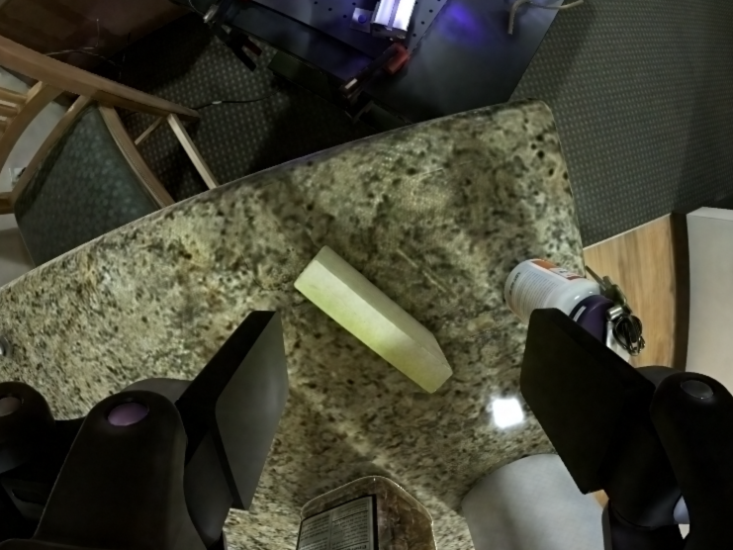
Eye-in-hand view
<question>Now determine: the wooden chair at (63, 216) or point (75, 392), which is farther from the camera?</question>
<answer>the wooden chair at (63, 216)</answer>
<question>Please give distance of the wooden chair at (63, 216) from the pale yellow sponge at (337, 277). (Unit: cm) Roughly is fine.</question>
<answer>74 centimeters</answer>
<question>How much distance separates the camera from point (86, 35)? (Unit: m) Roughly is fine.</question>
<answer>0.76 meters</answer>
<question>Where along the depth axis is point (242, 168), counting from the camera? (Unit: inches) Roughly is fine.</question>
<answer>47 inches</answer>
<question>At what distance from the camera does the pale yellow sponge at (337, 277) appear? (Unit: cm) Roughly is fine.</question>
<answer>21 centimeters</answer>
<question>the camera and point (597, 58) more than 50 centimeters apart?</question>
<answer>yes</answer>
